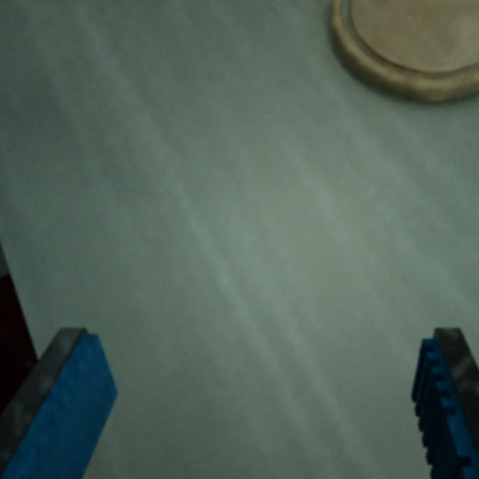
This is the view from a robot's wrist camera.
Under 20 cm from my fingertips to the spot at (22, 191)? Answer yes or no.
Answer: no
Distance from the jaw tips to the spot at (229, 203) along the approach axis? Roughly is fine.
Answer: 22 cm
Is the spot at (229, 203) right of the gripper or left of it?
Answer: left
